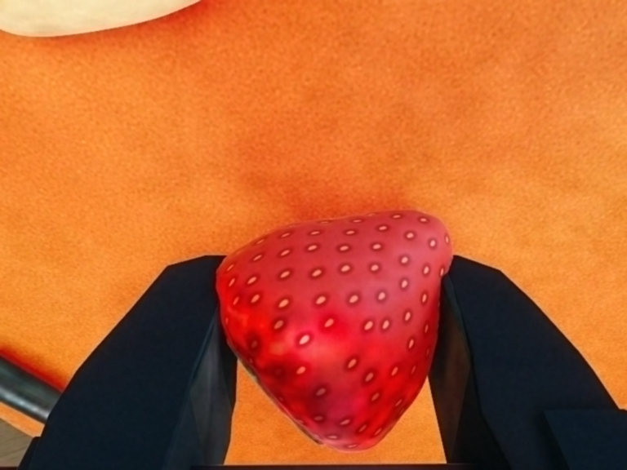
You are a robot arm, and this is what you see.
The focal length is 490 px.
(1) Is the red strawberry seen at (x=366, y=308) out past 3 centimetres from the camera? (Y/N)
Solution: Y
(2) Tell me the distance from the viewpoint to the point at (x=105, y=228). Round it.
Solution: around 12 centimetres
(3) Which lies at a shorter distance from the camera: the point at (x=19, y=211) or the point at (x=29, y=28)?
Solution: the point at (x=29, y=28)
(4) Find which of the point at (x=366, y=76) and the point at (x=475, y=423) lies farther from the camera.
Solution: the point at (x=366, y=76)
